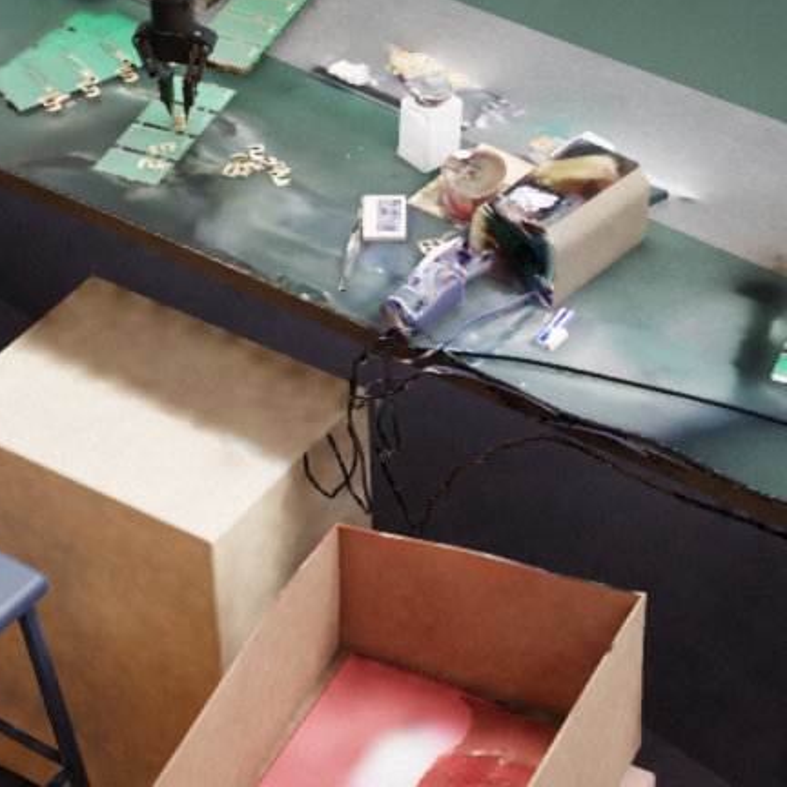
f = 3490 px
[request] Please estimate the real-world length of the brown box seen at (611, 194), taking its longest visible dimension. Give it in m.
[reply] 0.19 m
[request] How wide is the brown box seen at (611, 194), in m?
[reply] 0.13 m
[request] How far from the camera would you say the brown box seen at (611, 194) is, in m?
[reply] 3.66 m
